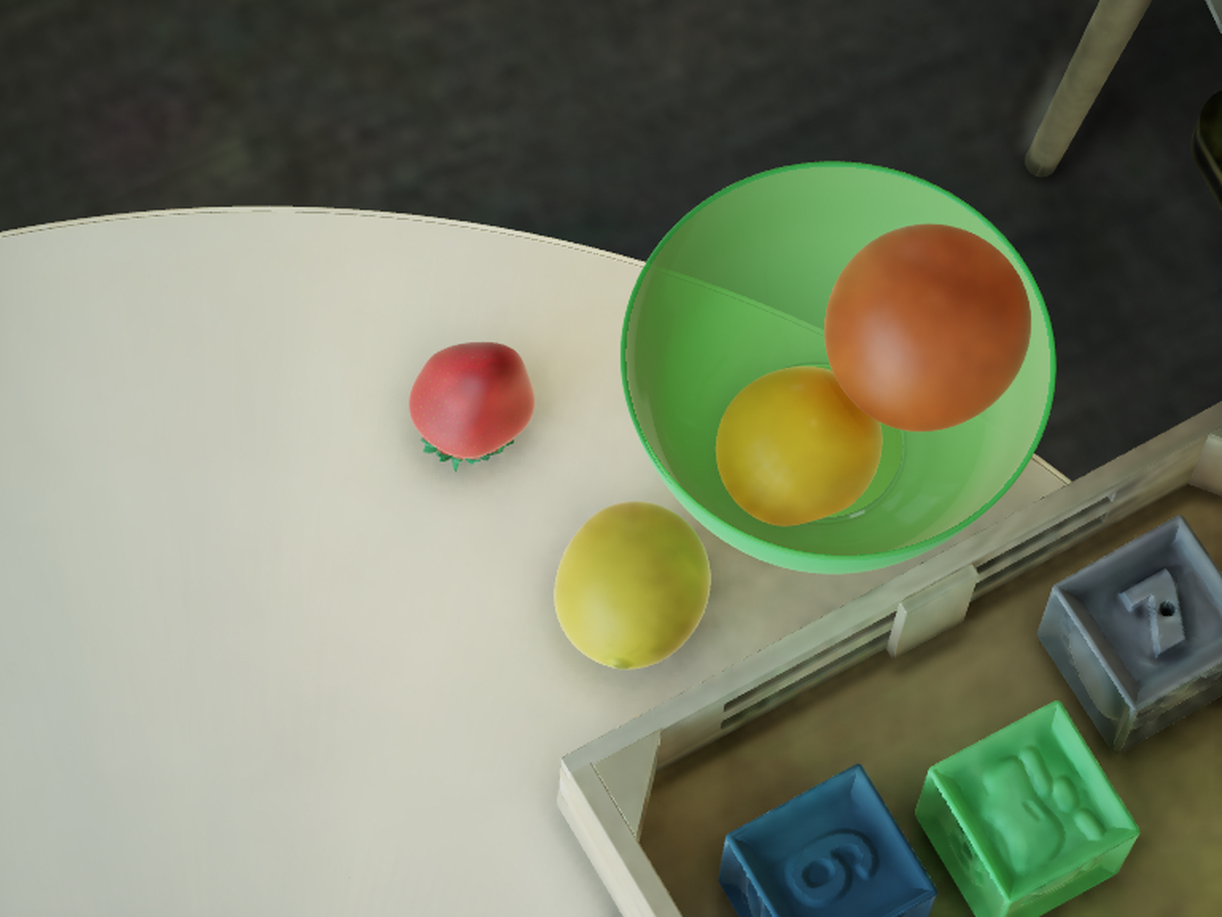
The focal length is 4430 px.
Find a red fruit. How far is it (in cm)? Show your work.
Position in the image: (463, 419)
Endpoints: (413, 422), (530, 380)
Size in pixels = √((530 − 413)² + (422 − 380)²) = 124 px
Physical size ≈ 4.5 cm
Distance from the camera = focal length × physical size ÷ size in pixels = 4430 × 4.5 ÷ 124 = 160.8 cm
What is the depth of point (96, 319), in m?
1.65
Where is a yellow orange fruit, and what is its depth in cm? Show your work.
Position in the image: (805, 475)
Endpoints: (741, 391), (848, 506)
Size in pixels = √((848 − 741)² + (506 − 391)²) = 157 px
Physical size ≈ 5.6 cm
Distance from the camera = focal length × physical size ÷ size in pixels = 4430 × 5.6 ÷ 157 = 158.0 cm
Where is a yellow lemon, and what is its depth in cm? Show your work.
Position in the image: (629, 581)
Endpoints: (585, 655), (678, 515)
Size in pixels = √((678 − 585)² + (655 − 515)²) = 168 px
Physical size ≈ 6.0 cm
Distance from the camera = focal length × physical size ÷ size in pixels = 4430 × 6.0 ÷ 168 = 158.2 cm
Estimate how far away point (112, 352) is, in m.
1.64
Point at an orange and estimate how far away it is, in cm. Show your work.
Position in the image: (942, 366)
Endpoints: (852, 401), (1000, 253)
Size in pixels = √((1000 − 852)² + (401 − 253)²) = 209 px
Physical size ≈ 7.4 cm
Distance from the camera = focal length × physical size ÷ size in pixels = 4430 × 7.4 ÷ 209 = 156.9 cm
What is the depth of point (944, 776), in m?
1.53
